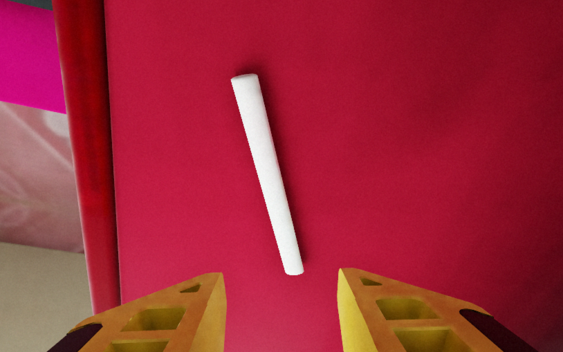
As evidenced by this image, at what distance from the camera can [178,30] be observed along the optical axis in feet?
0.285

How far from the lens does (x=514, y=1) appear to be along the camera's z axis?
0.085 meters

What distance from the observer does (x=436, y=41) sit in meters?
0.090

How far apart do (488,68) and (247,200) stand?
3.34 inches

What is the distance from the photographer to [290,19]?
0.086m

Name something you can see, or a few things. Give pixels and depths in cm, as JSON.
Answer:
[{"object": "white stick", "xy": [268, 155], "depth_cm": 10.2}]

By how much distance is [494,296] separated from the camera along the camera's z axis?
0.146 m

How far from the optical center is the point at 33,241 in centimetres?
100.8

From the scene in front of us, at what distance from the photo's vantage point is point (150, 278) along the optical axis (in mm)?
136

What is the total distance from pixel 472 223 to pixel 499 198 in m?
0.013

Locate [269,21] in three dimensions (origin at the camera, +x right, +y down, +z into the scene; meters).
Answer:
(-0.003, -0.040, 0.086)

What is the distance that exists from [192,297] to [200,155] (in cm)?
4.7

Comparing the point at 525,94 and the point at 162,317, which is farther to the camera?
the point at 525,94

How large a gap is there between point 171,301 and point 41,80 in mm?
238

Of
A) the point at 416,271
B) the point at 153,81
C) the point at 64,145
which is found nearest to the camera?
the point at 153,81

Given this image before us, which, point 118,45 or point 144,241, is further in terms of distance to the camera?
point 144,241

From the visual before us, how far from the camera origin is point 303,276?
13.7 cm

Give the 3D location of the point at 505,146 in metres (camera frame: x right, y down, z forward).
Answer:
(0.074, -0.009, 0.107)
